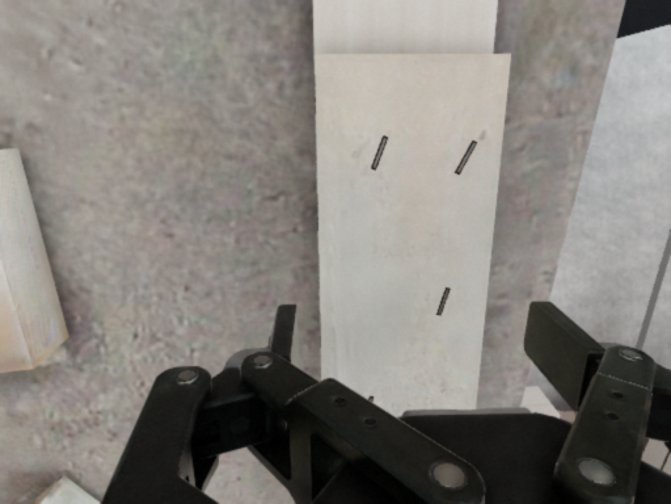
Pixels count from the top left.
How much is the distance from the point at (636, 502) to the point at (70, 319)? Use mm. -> 244 millimetres
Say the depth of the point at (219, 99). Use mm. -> 199 millimetres
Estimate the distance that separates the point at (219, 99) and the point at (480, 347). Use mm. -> 169 millimetres
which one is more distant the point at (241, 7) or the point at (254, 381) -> The point at (241, 7)
